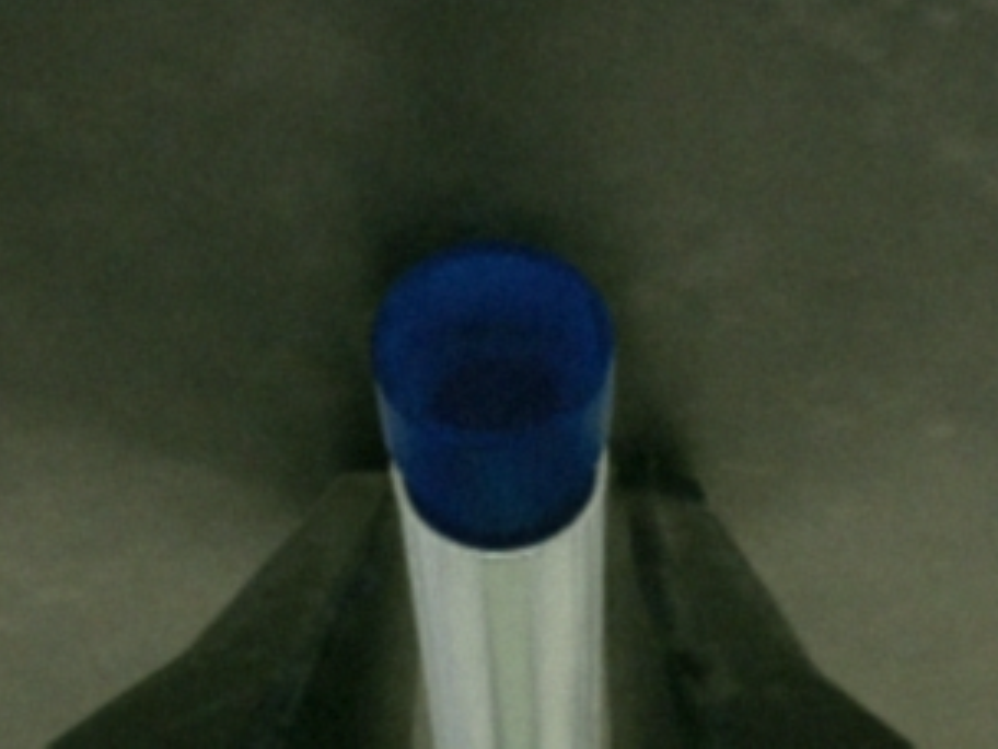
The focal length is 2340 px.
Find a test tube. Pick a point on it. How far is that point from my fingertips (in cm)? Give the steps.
Where the fingertips would meet: at (506, 453), depth ≈ 14.5 cm
Test tube: at (543, 622), depth ≈ 13.6 cm
Ahead = object depth − fingertip depth = 13.6 − 14.5 = -0.9 cm
Right of the fingertips ≈ 0.2 cm
Down from the fingertips ≈ 0.9 cm
Distance = √(ahead² + right² + down²) = √((-0.9)² + 0.2² + 0.9²) = 1.3 cm
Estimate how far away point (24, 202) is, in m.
0.12
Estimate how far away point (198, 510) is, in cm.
15.2
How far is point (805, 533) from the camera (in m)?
0.15
